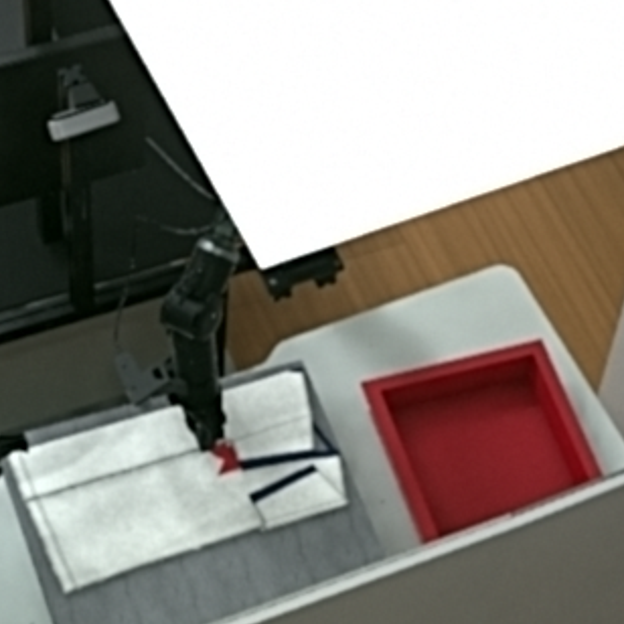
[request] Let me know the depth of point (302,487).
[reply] Roughly 3.19 m.
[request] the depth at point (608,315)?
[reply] Roughly 4.41 m.
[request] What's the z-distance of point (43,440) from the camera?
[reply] Roughly 3.22 m.
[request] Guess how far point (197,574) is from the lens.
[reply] Roughly 3.11 m.
